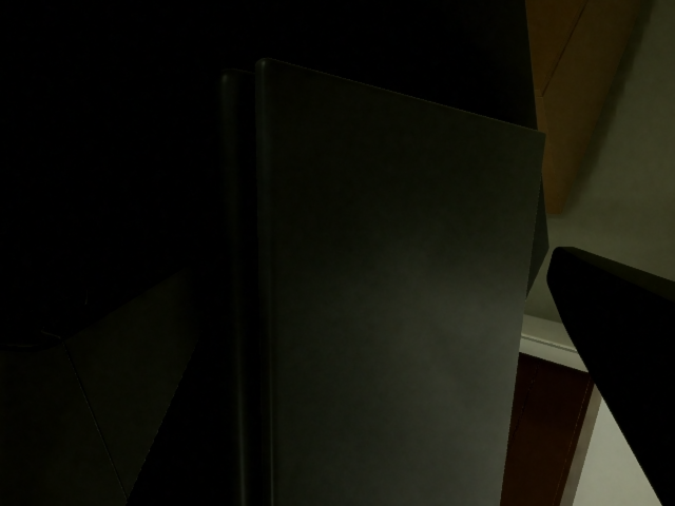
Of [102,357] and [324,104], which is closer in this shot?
[102,357]

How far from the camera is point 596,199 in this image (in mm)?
1265

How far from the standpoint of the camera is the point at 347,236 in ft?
0.39

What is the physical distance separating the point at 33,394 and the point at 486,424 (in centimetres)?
25.8

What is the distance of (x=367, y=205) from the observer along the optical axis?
125 millimetres

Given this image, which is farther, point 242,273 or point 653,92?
point 653,92

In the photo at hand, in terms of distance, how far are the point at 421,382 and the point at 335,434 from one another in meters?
0.06

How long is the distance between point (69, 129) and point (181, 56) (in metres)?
0.03

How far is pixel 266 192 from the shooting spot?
9.6 centimetres

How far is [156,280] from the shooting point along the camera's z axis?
3.15 inches

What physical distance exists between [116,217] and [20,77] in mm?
33

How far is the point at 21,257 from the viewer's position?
0.09m

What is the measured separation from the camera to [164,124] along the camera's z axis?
0.338 ft

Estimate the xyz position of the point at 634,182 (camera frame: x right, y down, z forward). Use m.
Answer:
(0.896, -0.212, 1.239)

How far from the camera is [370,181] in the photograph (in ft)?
0.41

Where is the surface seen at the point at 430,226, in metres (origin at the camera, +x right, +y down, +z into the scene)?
(0.036, -0.010, 0.159)

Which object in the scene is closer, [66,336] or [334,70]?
[66,336]
